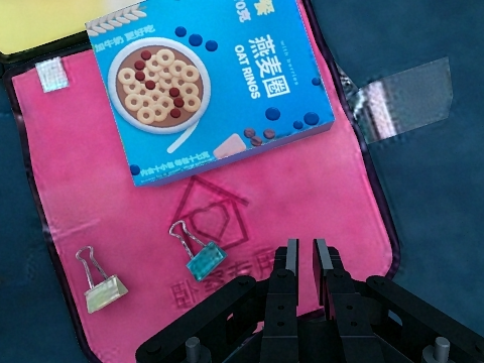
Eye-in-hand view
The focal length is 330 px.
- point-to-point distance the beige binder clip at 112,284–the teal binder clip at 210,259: 8.9 centimeters
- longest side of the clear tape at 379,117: 9.2 centimeters
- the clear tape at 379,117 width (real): 5.3 centimeters
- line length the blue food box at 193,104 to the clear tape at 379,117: 16.3 centimeters
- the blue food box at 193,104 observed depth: 25.6 centimeters
